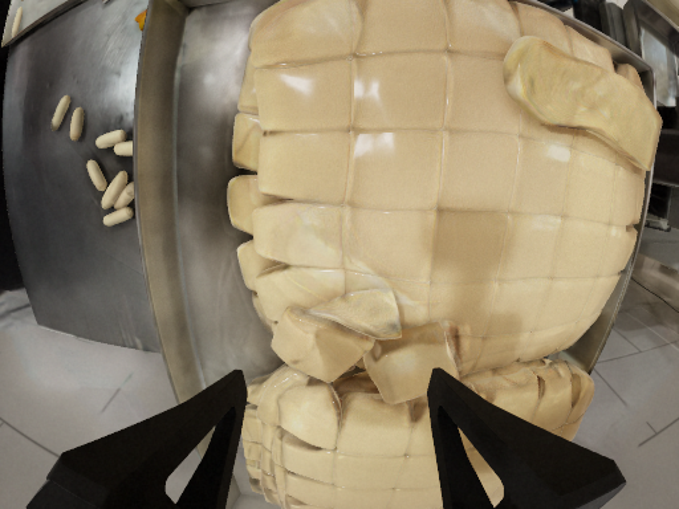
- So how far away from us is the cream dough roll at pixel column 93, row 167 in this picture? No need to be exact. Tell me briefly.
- Approximately 0.45 m.
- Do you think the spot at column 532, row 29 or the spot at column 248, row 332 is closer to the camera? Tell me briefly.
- Going with the spot at column 532, row 29.
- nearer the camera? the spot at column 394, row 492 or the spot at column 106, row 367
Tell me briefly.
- Looks like the spot at column 394, row 492.
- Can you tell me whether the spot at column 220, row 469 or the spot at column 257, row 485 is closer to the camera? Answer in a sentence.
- I'd say the spot at column 220, row 469.
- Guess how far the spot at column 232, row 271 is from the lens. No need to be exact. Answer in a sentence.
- I'd estimate 0.21 m.
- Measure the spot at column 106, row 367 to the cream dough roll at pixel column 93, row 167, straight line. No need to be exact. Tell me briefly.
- Roughly 0.47 m.
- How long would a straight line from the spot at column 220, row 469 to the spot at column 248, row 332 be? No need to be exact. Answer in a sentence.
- It's about 0.15 m.
